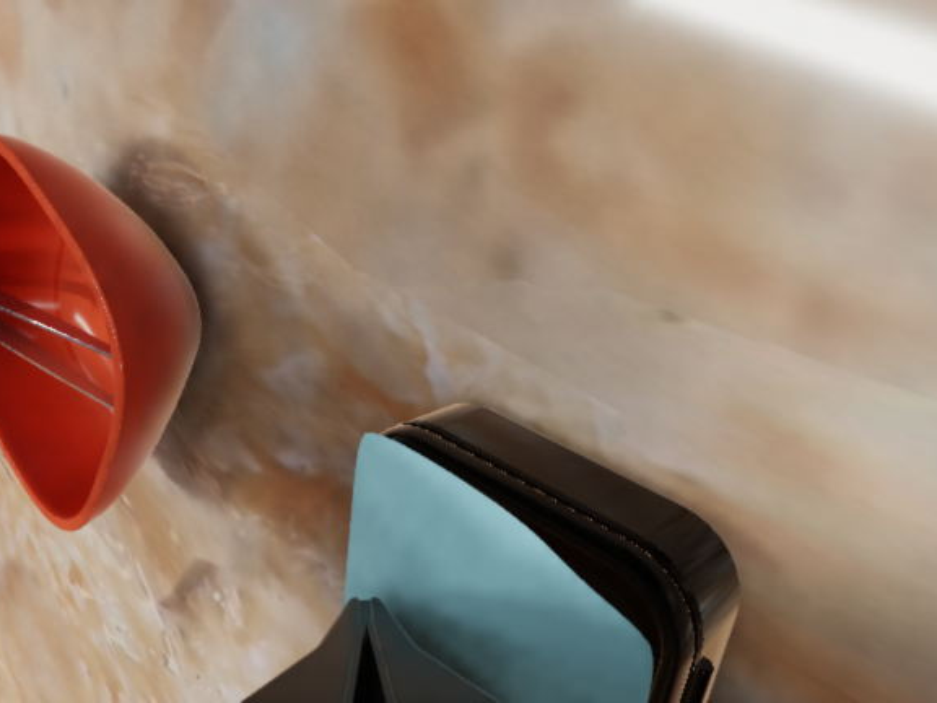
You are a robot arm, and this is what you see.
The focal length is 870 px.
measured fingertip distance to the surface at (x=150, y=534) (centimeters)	14.0
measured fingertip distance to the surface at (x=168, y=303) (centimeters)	8.9
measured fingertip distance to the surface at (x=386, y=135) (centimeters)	9.3
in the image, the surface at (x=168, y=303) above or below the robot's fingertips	above
